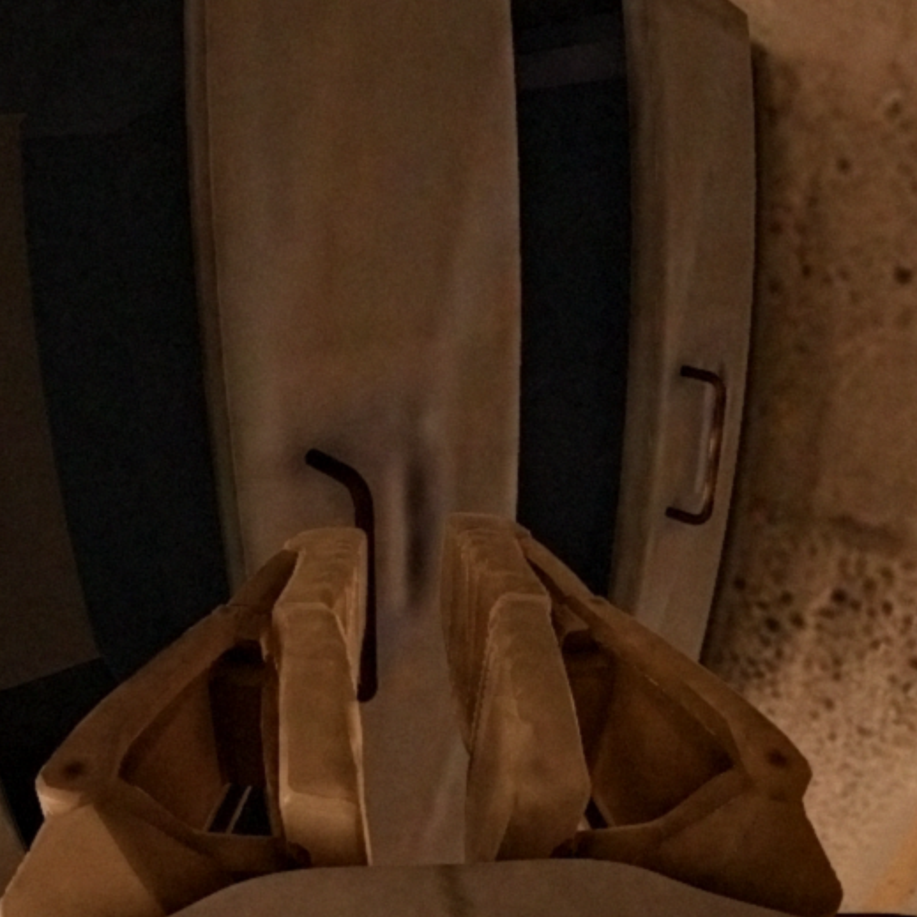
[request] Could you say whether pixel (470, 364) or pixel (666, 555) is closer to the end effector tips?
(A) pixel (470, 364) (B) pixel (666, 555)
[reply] (A) pixel (470, 364)
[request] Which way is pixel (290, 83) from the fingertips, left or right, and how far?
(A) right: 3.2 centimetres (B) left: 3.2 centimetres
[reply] (B) left: 3.2 centimetres
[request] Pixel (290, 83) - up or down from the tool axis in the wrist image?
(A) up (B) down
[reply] (A) up
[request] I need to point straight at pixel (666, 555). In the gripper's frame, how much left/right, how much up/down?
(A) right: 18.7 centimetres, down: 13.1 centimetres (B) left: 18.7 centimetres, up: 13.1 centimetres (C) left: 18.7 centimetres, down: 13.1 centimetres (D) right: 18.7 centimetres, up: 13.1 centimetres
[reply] (A) right: 18.7 centimetres, down: 13.1 centimetres
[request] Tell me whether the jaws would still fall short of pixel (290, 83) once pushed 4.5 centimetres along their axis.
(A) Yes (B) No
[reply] (A) Yes
